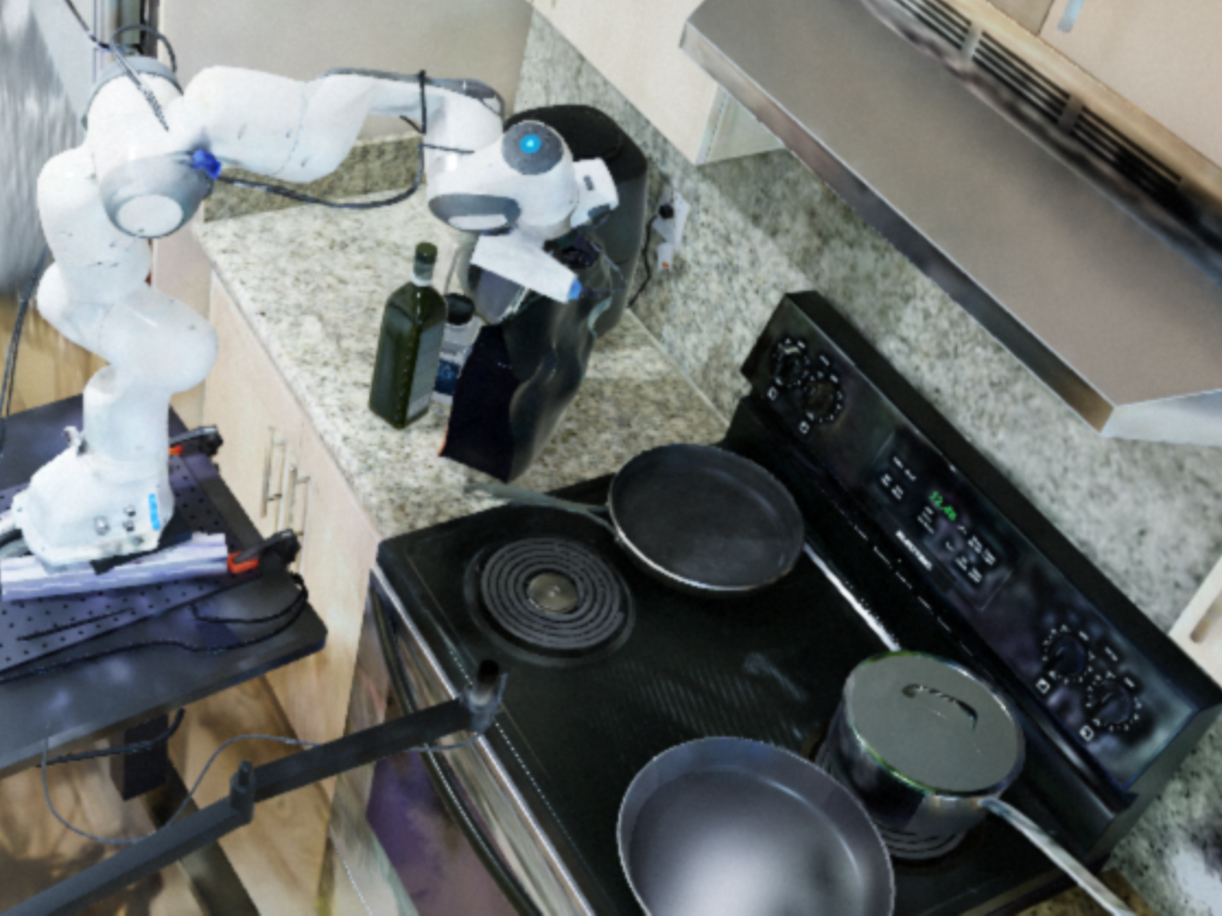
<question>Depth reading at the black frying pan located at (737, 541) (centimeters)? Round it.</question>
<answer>220</answer>
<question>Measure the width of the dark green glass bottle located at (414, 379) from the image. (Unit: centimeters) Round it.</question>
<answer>9</answer>
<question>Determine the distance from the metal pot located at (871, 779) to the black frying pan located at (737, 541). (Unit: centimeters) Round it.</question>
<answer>43</answer>
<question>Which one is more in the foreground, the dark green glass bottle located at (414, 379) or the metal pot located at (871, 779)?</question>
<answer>metal pot</answer>
